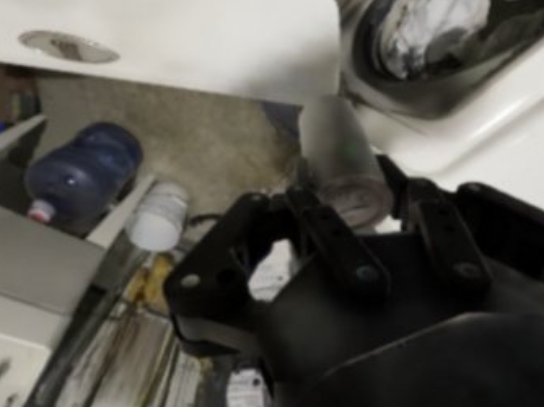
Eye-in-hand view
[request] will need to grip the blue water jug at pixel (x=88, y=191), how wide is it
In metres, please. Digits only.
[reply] 0.266
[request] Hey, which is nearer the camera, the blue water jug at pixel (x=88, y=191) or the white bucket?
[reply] blue water jug
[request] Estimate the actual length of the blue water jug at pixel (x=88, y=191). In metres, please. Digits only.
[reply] 0.493
